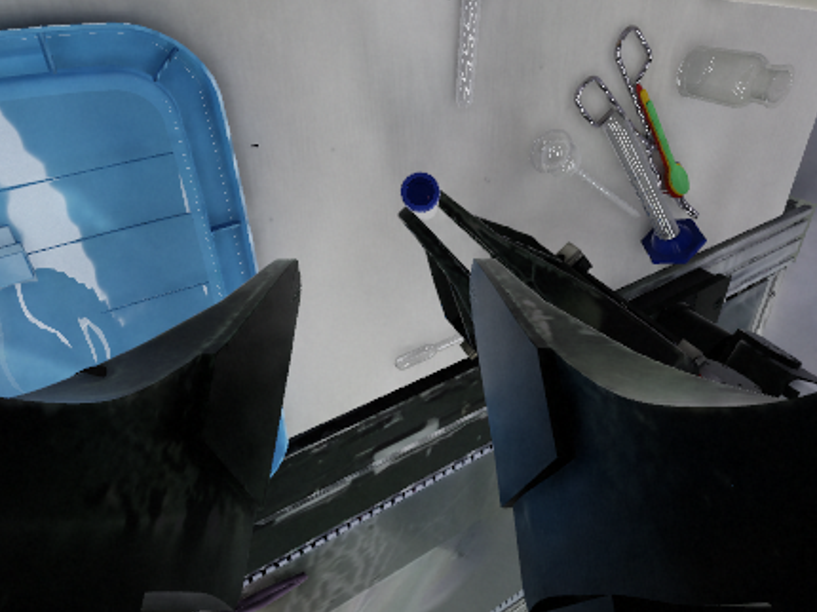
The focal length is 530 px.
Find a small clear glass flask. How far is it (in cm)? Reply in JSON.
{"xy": [745, 69], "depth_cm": 41.7}
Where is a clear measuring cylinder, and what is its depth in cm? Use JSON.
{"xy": [662, 240], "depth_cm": 51.6}
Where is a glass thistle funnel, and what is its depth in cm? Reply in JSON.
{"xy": [551, 147], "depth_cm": 42.4}
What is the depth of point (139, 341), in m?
0.318
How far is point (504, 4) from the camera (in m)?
0.353
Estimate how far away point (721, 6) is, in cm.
45.5
